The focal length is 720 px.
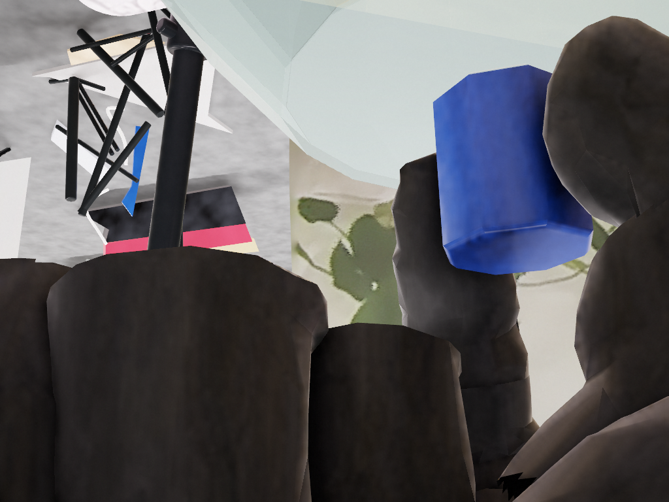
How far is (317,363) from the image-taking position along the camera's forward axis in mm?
64

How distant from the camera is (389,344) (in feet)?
0.210

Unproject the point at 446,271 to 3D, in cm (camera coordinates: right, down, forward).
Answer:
(1.9, 0.3, 12.1)

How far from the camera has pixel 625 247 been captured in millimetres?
62

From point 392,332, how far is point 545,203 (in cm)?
4.2

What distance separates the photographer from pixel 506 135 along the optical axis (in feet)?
0.335

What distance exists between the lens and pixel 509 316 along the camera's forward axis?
125 mm

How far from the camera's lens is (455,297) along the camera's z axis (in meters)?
0.122

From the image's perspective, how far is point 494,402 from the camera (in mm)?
119

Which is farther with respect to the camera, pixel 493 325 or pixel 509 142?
pixel 493 325

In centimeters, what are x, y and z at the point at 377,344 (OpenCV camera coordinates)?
(0.4, 0.8, 6.4)

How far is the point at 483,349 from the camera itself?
0.122 m

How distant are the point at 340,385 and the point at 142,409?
0.068ft

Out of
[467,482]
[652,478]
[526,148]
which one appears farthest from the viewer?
[526,148]

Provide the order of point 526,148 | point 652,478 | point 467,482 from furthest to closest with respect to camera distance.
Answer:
point 526,148
point 467,482
point 652,478

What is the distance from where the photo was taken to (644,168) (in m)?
0.072

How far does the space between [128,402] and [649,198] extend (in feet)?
0.172

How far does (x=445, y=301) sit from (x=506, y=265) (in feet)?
0.047

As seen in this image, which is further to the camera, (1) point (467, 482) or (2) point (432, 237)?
(2) point (432, 237)

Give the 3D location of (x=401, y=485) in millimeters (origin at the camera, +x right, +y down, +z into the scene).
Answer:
(5, 18, 57)
